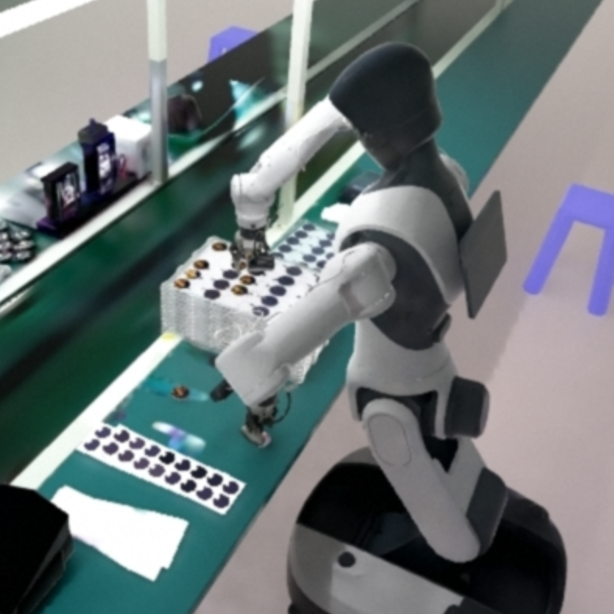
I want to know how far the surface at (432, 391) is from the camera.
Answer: 1.93 meters
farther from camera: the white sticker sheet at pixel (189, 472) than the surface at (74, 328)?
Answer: no
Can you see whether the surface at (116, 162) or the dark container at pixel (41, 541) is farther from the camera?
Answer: the surface at (116, 162)
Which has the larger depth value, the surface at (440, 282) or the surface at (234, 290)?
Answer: the surface at (234, 290)
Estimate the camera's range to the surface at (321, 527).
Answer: 2.38 meters
